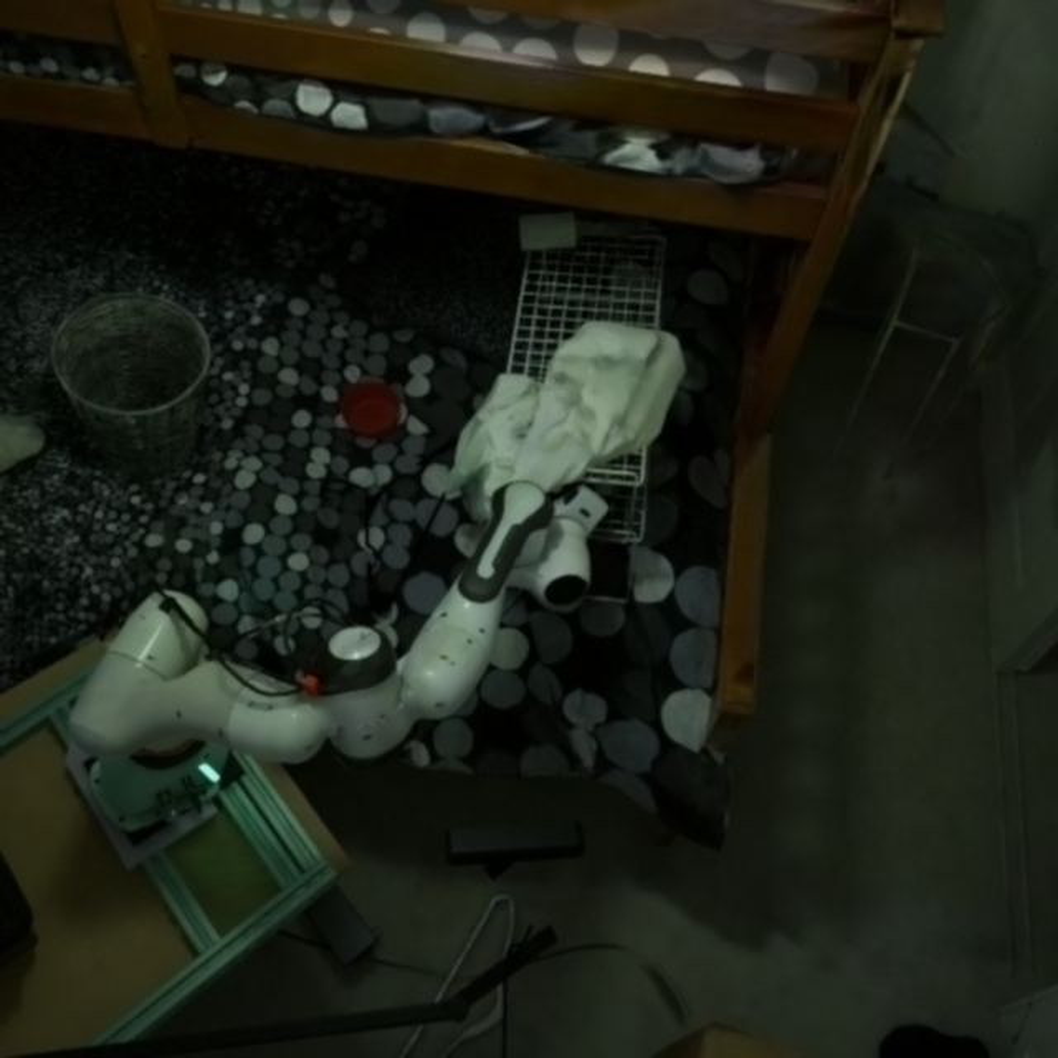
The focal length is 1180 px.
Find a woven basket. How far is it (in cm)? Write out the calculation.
Location: (118, 435)
Edge pixels: (100, 296), (187, 459)
Span in pixels = sqrt((187 - 100)^2 + (459 - 296)^2) = 185 px
True span ≈ 34.3 cm
Distance = focal length * true span / span in pixels = 1180 * 34.3 / 185 = 218.8 cm
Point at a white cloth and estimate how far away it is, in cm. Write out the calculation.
Location: (561, 425)
Edge pixels: (454, 464), (682, 353)
Span in pixels = sqrt((682 - 454)^2 + (464 - 353)^2) = 254 px
True span ≈ 43.7 cm
Distance = focal length * true span / span in pixels = 1180 * 43.7 / 254 = 203.0 cm
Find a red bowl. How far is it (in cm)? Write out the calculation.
Location: (376, 422)
Edge pixels: (340, 410), (399, 410)
Span in pixels = 399 - 340 = 59 px
True span ≈ 12.0 cm
Distance = focal length * true span / span in pixels = 1180 * 12.0 / 59 = 240.0 cm
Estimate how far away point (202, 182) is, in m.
2.671
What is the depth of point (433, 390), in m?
2.403
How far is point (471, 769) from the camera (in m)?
2.252
